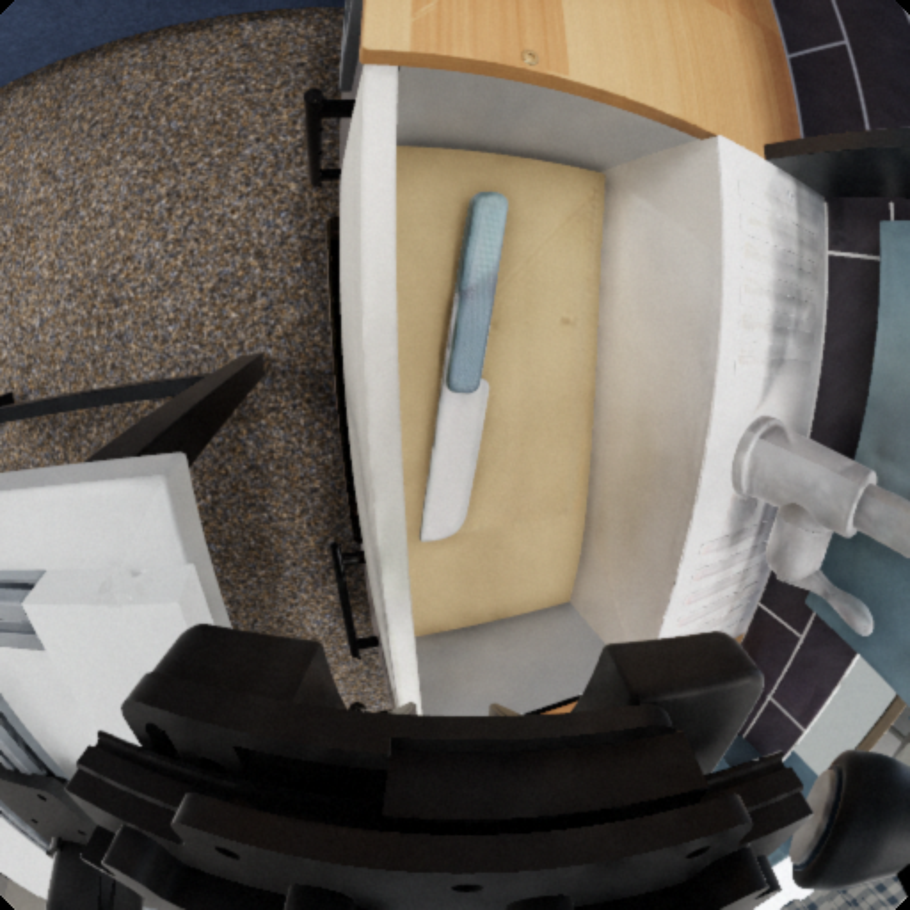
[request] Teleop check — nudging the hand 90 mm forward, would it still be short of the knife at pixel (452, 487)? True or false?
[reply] True
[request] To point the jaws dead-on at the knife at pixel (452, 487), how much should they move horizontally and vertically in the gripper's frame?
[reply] Left by 1 mm, up by 36 mm
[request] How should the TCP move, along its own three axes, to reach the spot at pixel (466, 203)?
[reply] Right by 7 mm, up by 202 mm, forward by 137 mm
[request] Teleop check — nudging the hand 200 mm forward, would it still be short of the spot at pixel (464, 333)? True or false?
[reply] False
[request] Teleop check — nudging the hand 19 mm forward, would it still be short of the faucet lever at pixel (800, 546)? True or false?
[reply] True
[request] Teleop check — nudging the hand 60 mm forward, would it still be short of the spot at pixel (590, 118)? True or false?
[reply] True
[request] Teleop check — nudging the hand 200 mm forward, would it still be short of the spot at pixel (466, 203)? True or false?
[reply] False
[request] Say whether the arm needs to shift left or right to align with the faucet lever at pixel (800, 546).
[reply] Right
